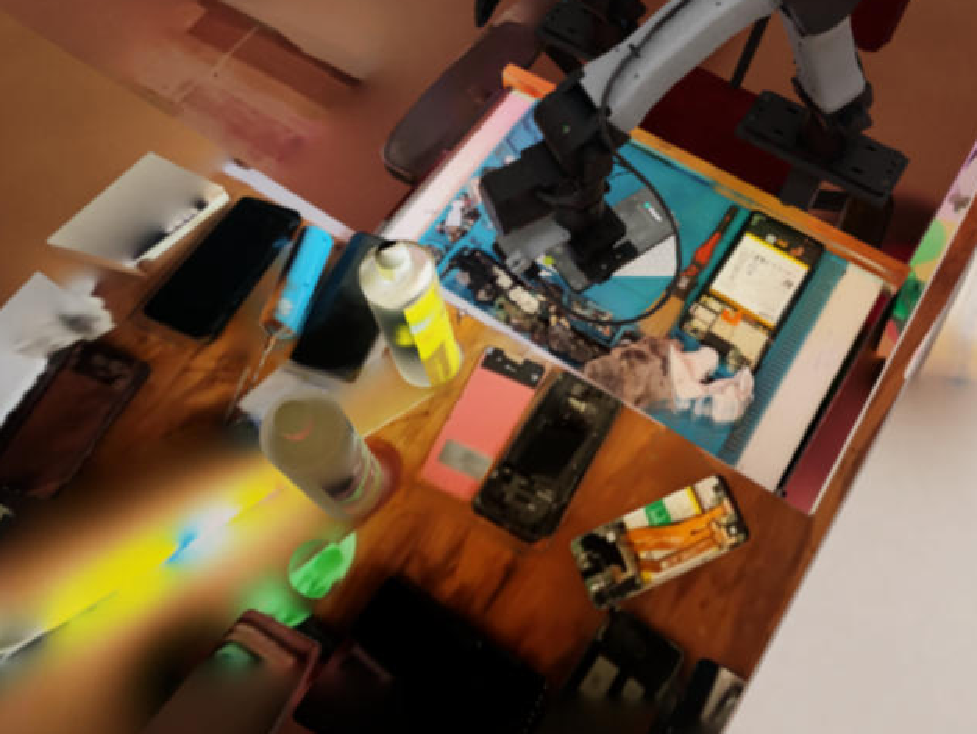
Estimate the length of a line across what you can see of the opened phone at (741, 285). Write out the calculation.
Actual size ≈ 9.7 cm
Opposite edges: (714, 268), (784, 313)
Size in the image = √((784 - 714)² + (313 - 268)²) = 83 px
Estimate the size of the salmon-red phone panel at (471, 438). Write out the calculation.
Actual size ≈ 16.1 cm
Opposite edges: (442, 493), (517, 356)
Size in the image = √((517 - 442)² + (493 - 356)²) = 156 px
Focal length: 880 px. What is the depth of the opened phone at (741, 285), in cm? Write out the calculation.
Distance from the camera = focal length · actual size / size in the image = 880 · 9.7 / 83 = 102.8 cm
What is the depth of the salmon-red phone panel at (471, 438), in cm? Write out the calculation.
Distance from the camera = focal length · actual size / size in the image = 880 · 16.1 / 156 = 90.8 cm
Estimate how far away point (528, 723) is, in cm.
76.3
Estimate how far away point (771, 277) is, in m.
1.07
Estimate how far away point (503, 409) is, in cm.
90.4
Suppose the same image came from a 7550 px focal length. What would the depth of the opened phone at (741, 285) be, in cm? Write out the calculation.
Distance from the camera = focal length · actual size / size in the image = 7550 · 9.7 / 83 = 882.3 cm
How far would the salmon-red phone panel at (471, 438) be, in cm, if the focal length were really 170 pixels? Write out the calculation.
Distance from the camera = focal length · actual size / size in the image = 170 · 16.1 / 156 = 17.5 cm
